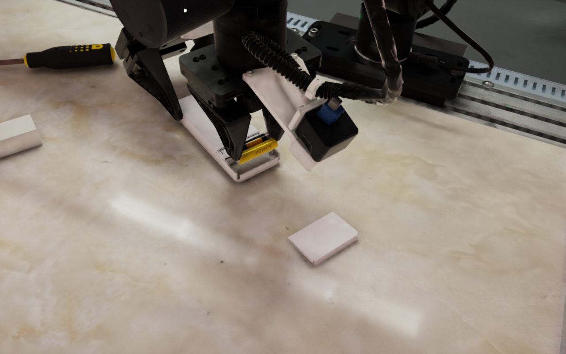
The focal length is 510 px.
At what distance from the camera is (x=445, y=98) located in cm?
58.1

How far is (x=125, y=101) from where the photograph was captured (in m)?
0.580

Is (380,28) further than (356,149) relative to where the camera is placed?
No

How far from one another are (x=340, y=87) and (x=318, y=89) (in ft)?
0.048

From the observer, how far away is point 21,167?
50.4cm

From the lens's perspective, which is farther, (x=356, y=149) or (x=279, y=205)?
(x=356, y=149)

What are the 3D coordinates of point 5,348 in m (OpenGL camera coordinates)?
(-0.204, -0.125, -0.374)

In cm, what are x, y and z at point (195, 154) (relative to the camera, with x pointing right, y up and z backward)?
(-9.0, 2.3, -52.4)

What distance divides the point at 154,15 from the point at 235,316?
22.9cm

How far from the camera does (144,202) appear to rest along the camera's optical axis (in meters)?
0.477

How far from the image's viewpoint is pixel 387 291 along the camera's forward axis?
1.370 ft

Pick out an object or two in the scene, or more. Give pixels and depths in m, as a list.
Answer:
- yellow battery [258,151]: 0.486 m
- black screwdriver [33,60]: 0.601 m

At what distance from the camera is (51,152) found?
0.520 metres

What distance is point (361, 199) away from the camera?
19.17 inches

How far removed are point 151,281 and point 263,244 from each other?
9.9cm

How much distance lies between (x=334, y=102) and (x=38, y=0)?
0.588 meters

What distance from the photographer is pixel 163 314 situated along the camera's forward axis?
1.303 feet

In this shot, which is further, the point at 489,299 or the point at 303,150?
the point at 489,299
